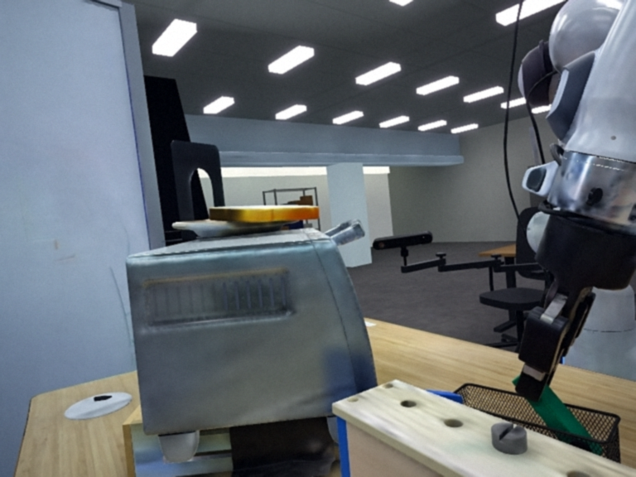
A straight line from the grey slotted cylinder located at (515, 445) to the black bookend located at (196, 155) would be 600 millimeters long.
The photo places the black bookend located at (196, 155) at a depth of 687 millimeters.
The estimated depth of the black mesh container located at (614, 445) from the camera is 366 millimeters.
